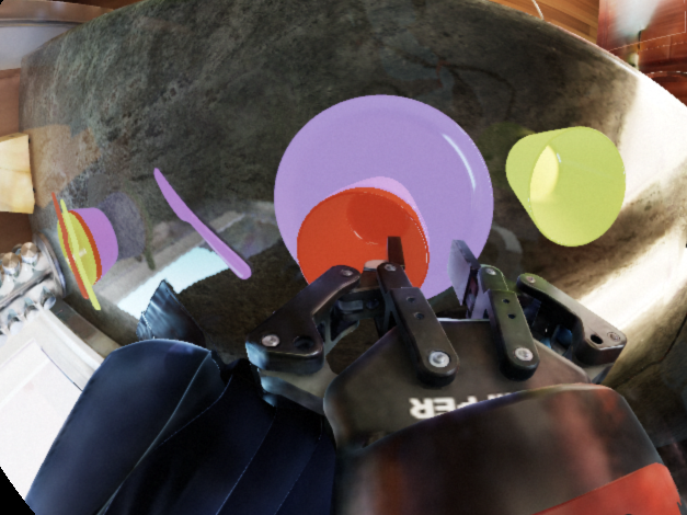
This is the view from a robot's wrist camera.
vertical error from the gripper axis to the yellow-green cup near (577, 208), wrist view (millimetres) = up: 24
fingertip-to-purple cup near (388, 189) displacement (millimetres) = left: 21, up: 36, forward: 9
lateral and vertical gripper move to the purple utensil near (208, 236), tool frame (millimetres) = left: 211, down: 38
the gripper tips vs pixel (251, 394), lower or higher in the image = higher
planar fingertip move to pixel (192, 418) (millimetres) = left: 274, down: 276
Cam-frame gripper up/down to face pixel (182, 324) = down
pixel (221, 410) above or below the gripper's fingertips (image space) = below
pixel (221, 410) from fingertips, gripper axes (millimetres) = left: 235, down: 275, forward: 54
